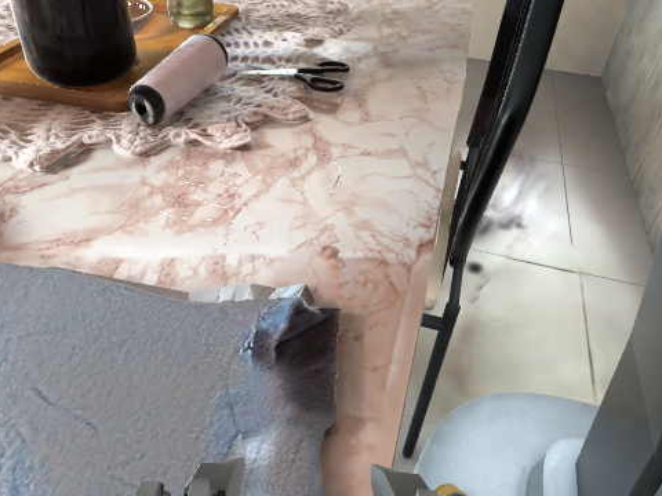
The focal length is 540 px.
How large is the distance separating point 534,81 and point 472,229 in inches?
10.33

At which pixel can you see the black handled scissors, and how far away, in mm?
(306, 76), 608 mm

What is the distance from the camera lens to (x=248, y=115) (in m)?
0.537

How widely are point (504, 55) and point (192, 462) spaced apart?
0.927 m

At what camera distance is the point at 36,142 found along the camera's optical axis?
473 millimetres

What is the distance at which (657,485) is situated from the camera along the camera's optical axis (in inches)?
20.00

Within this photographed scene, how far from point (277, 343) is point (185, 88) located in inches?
12.36

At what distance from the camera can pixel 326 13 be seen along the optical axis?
0.807 metres

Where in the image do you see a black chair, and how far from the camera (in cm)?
(487, 160), 67.4 cm

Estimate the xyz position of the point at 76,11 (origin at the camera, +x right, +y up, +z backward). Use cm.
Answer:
(-23.9, 22.2, -49.8)

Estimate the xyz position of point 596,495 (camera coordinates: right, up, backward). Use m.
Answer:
(0.304, -0.284, -0.639)

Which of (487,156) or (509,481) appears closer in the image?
(487,156)

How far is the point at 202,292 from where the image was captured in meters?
0.350

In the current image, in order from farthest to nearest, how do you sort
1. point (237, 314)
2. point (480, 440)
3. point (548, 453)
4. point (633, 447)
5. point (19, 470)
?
point (480, 440)
point (548, 453)
point (633, 447)
point (237, 314)
point (19, 470)

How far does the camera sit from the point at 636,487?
524 millimetres

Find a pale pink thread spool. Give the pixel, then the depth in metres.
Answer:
(177, 68), 0.518 metres

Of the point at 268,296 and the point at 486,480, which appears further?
the point at 486,480

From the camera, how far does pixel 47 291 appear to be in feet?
1.095

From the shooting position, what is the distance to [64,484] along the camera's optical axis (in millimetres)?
243

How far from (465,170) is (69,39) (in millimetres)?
907
